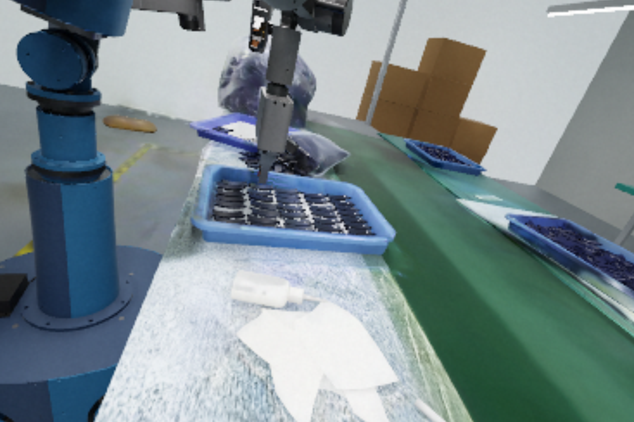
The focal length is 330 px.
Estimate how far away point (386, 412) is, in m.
0.32
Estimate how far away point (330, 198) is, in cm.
74.7
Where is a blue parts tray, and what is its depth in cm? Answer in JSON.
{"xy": [221, 237], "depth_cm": 50.2}
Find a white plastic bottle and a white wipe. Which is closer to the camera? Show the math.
White plastic bottle: pixel (258, 291), depth ≈ 39.7 cm
White wipe: pixel (363, 365), depth ≈ 35.0 cm
Comparison: 35.0 < 39.7
Answer: white wipe
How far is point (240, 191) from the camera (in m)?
0.66
